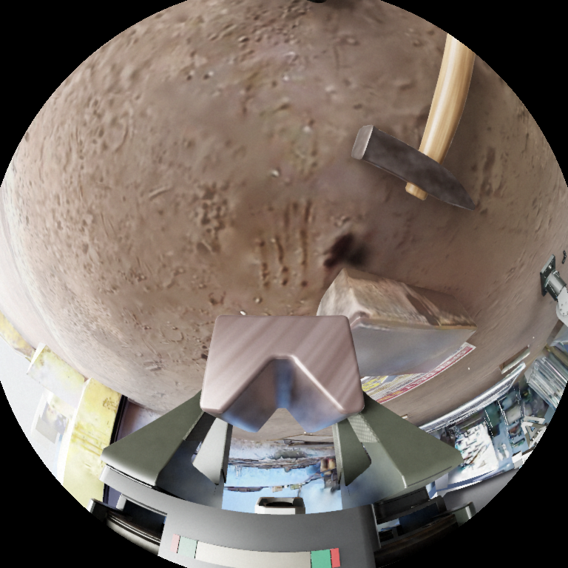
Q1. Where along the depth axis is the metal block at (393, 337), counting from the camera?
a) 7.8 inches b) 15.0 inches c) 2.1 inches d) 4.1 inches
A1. a) 7.8 inches

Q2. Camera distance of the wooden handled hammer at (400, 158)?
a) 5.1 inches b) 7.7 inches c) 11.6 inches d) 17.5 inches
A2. a) 5.1 inches

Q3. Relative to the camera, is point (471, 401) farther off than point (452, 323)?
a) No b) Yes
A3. b) Yes

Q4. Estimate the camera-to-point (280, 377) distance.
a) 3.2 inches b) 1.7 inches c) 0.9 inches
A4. a) 3.2 inches

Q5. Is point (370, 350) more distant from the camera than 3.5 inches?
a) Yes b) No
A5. a) Yes

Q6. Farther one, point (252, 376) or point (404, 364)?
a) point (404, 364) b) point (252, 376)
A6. a) point (404, 364)

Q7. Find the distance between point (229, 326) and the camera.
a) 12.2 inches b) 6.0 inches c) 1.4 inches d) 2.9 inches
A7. d) 2.9 inches

